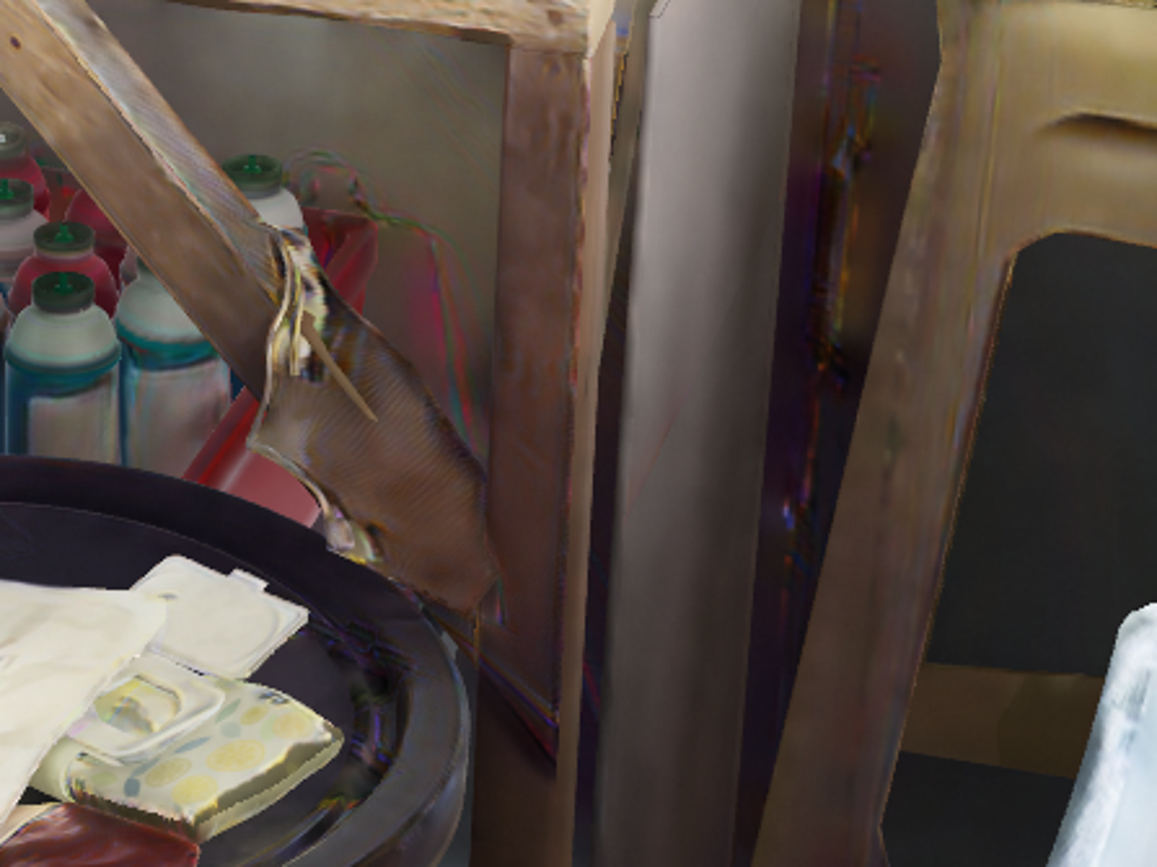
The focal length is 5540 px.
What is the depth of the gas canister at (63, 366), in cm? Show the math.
Real span ~ 6.1 cm
Opposite edges: (5, 365), (118, 368)
Span in pixels = sqrt((118 - 5)**2 + (368 - 365)**2) = 113 px
Distance from the camera = focal length * real span / span in pixels = 5540 * 6.1 / 113 = 299.1 cm
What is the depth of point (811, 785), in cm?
290.9
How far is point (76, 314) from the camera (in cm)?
296.7
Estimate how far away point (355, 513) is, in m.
2.618
